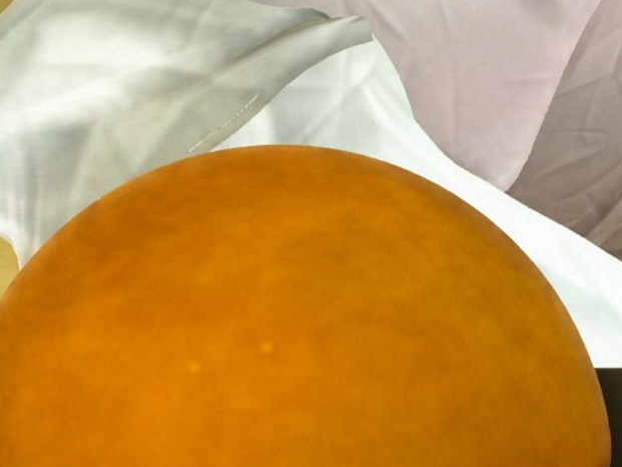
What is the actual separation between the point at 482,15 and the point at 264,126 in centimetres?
13.3

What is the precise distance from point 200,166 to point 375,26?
8.76 inches

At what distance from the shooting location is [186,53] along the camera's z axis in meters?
0.258

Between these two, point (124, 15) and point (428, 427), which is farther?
point (124, 15)

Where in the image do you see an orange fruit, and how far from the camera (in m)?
(196,409), 0.132 m

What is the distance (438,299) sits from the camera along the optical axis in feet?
0.459

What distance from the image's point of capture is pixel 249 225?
14.2 cm

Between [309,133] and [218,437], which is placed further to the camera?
[309,133]

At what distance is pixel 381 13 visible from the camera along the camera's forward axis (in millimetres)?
371

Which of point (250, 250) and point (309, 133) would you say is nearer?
point (250, 250)

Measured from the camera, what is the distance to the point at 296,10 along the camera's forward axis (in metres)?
0.249

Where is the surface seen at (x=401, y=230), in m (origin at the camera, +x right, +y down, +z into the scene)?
(0.009, 0.000, 0.144)

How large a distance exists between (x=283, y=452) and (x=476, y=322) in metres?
0.024

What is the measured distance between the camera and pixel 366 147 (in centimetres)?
25.8

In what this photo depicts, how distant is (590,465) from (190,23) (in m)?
0.134

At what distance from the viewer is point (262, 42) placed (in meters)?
0.250

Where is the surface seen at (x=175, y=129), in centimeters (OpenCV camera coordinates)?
(-2.4, -1.8, 25.7)

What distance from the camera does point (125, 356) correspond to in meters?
0.136
